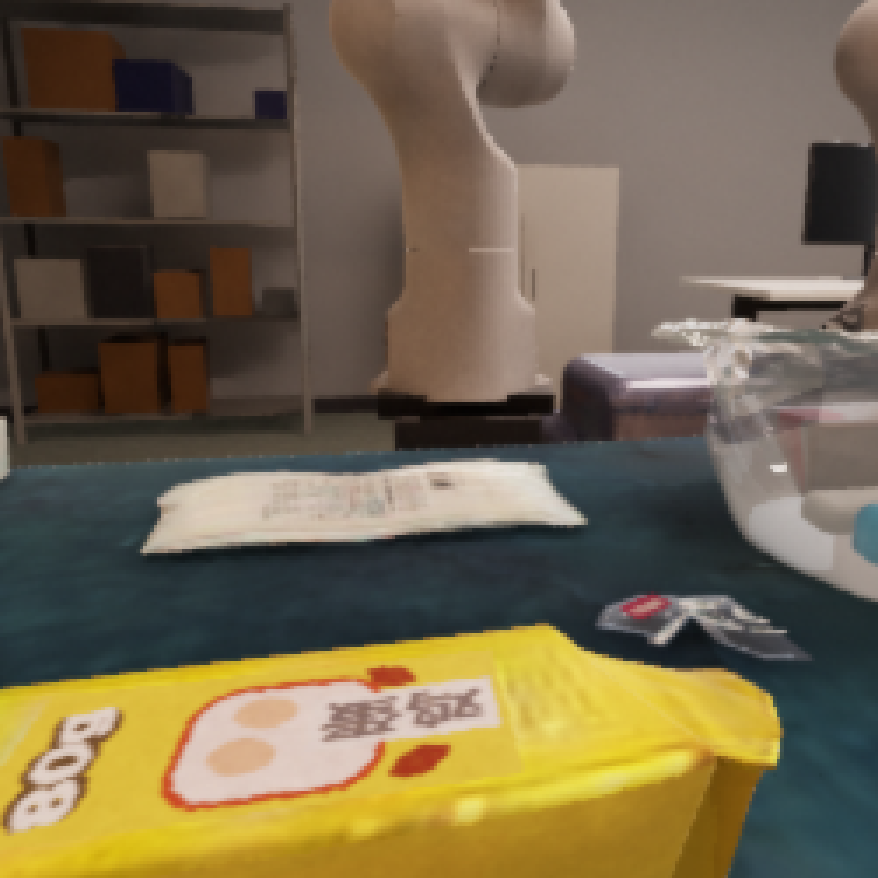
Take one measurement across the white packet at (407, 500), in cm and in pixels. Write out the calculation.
Physical size ~ 23.5 cm
Edge pixels: (165, 514), (555, 492)
Size in the image = sqrt((555 - 165)**2 + (514 - 492)**2) = 391 px
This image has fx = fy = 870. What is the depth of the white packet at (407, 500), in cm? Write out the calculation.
Depth = focal length * physical size / size in the image = 870 * 23.5 / 391 = 52.3 cm
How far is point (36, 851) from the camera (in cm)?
14.6
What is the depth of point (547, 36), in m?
0.807
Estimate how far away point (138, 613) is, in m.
0.396
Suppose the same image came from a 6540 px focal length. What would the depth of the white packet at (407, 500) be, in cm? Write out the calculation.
Depth = focal length * physical size / size in the image = 6540 * 23.5 / 391 = 393.1 cm
